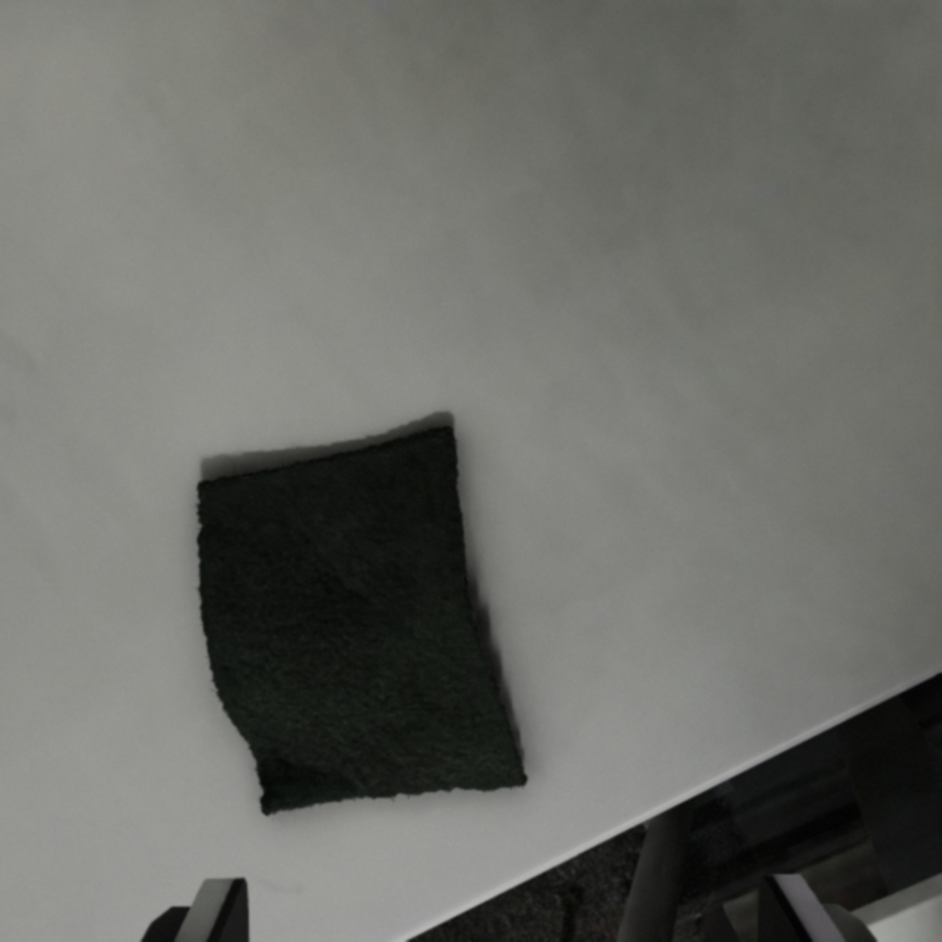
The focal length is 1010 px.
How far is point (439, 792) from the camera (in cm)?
41.6
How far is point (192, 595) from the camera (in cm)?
44.6
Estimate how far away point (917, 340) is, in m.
0.37
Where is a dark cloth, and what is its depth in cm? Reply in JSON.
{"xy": [315, 580], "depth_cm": 40.6}
